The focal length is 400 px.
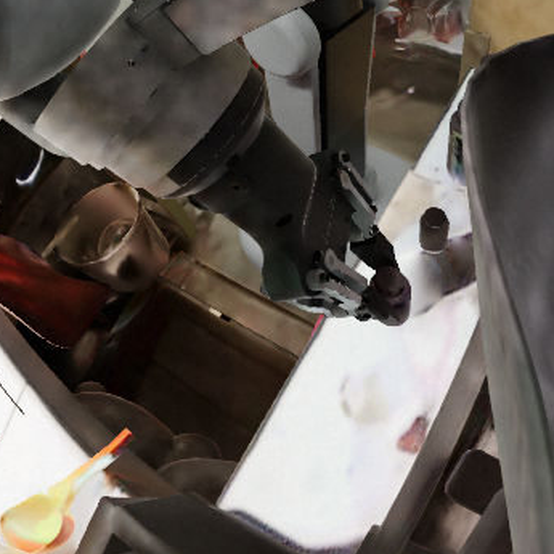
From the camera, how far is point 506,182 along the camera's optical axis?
97 millimetres

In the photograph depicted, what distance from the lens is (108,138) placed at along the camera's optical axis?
0.407ft

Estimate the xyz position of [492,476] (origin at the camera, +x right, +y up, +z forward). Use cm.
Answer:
(13.2, -13.1, 21.1)

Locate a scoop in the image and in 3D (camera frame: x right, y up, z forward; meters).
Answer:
(50, 521), at (-0.253, -0.248, 0.331)

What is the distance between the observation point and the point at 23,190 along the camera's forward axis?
37.84 inches

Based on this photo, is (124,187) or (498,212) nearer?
(498,212)

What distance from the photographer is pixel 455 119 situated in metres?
0.320

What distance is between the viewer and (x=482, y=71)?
0.071m

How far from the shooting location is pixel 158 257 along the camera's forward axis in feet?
4.717

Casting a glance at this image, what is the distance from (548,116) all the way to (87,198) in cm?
156.0

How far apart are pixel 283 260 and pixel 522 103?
12.9 centimetres

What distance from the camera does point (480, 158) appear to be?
3.11 inches

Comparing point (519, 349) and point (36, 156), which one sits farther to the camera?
point (36, 156)

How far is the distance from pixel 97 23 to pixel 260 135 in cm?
8.1

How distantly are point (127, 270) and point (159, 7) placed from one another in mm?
1364

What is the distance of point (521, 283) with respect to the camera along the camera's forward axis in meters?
0.115

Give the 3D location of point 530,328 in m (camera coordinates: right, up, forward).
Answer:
(0.090, -0.019, 0.123)

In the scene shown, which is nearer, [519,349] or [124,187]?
[519,349]
